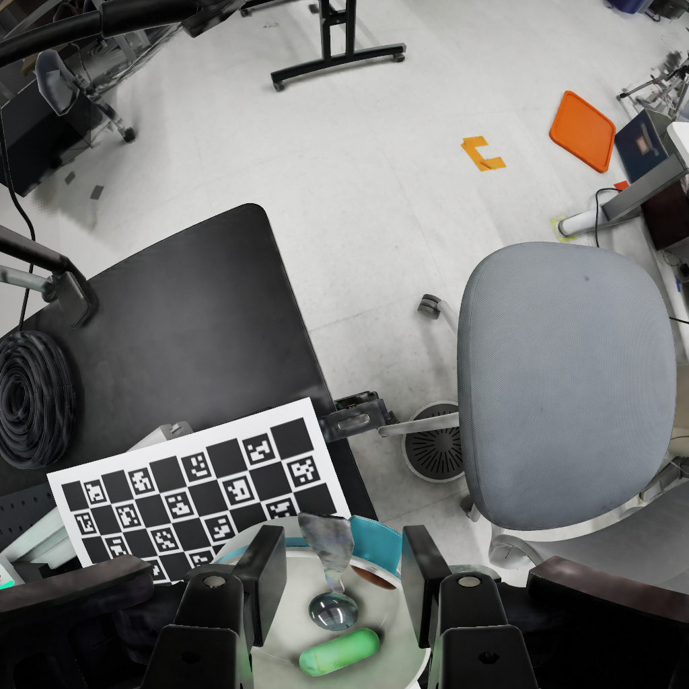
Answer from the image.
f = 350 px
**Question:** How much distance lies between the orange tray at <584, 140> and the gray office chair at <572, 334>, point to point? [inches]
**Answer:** About 50.9 inches.

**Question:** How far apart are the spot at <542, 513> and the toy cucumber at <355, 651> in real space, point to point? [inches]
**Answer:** About 17.7 inches.

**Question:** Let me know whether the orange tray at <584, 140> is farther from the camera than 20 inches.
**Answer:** Yes.

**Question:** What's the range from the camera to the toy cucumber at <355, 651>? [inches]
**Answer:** About 6.1 inches.

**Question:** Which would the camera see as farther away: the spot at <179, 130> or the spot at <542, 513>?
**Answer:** The spot at <179, 130>.

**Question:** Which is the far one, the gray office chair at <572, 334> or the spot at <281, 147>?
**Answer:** The spot at <281, 147>.

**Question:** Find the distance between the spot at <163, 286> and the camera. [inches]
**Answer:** About 10.0 inches.

